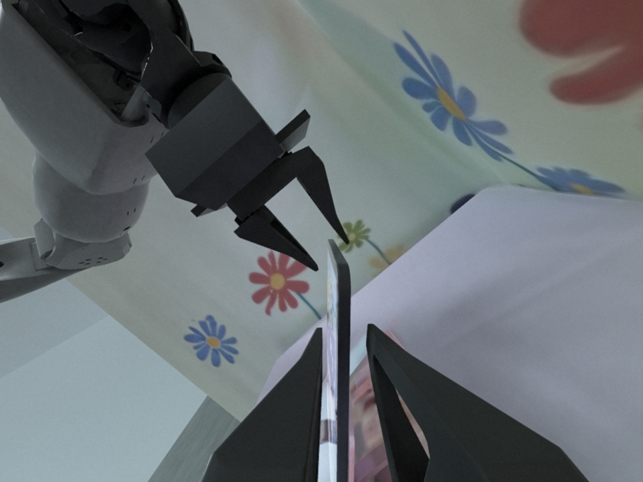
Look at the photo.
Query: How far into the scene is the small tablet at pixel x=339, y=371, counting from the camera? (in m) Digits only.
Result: 0.109
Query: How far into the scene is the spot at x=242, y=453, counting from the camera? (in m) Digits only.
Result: 0.043
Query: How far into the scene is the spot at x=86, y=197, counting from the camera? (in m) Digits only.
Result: 0.233
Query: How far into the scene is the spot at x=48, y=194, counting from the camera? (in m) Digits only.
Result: 0.234
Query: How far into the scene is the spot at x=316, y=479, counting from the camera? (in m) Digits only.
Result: 0.075
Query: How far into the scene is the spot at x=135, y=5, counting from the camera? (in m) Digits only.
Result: 0.110
